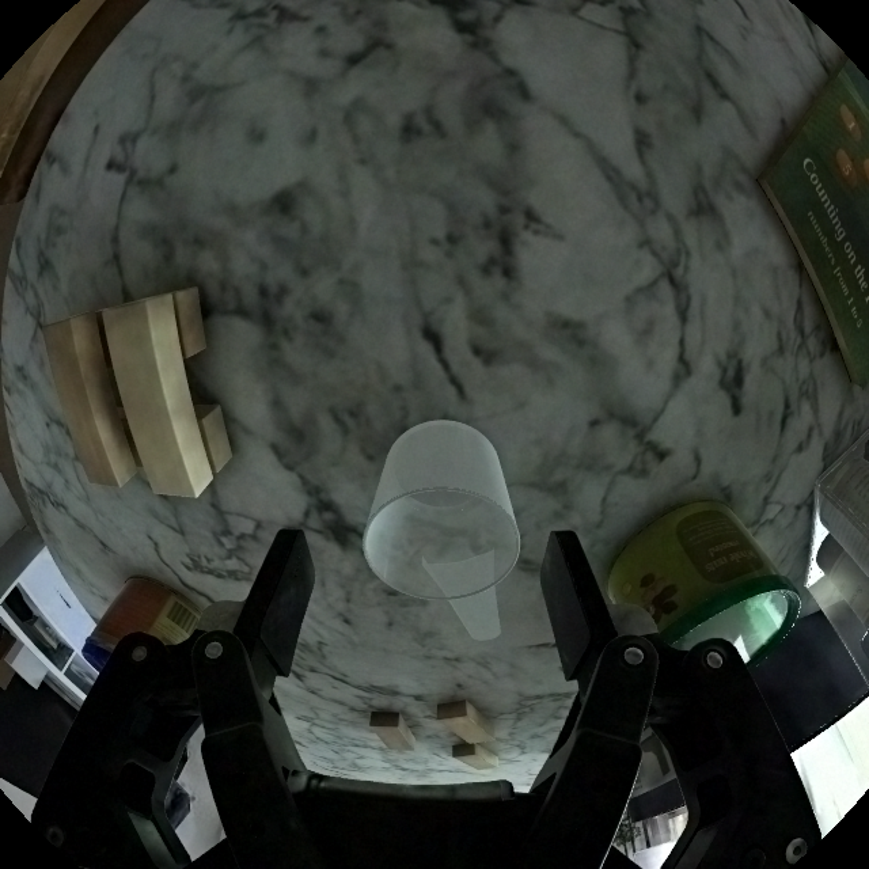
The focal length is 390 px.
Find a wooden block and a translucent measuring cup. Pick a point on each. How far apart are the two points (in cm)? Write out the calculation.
Wooden block: pixel (186, 326), depth ≈ 11.6 cm
Translucent measuring cup: pixel (448, 531), depth ≈ 15.2 cm
Gap in the image plane ≈ 12.3 cm
Depth gap = 15.2 − 11.6 = 3.6 cm
Straight-line distance = √(gap in the image plane² + depth gap²) = √(12.3² + 3.6²) = 12.8 cm
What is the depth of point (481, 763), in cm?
30.9
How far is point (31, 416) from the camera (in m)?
0.148
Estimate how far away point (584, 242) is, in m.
0.112
